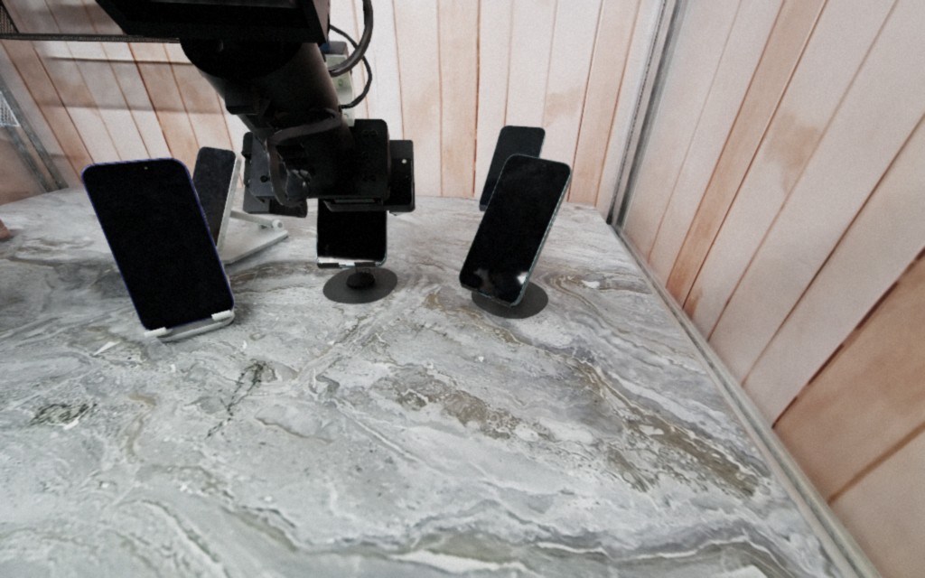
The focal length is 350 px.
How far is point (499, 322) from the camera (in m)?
0.358
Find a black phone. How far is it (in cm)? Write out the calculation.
Location: (496, 252)
Edges: (486, 296), (543, 159)
Size in the image = √((543 - 486)² + (296 - 159)²) = 148 px
Actual size ≈ 14.6 cm
Depth = focal length × actual size / size in the image = 350 × 14.6 / 148 = 34.5 cm
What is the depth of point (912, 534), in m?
0.210
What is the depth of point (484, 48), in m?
0.577
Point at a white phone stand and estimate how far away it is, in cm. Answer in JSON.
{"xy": [246, 243], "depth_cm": 48.8}
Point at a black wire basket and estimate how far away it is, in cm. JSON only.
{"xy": [60, 35], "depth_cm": 48.5}
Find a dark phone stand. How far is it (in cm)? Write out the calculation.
Location: (379, 280)
Edges: (326, 283), (397, 283)
Size in the image = 397 - 326 = 71 px
Actual size ≈ 8.5 cm
Depth = focal length × actual size / size in the image = 350 × 8.5 / 71 = 41.9 cm
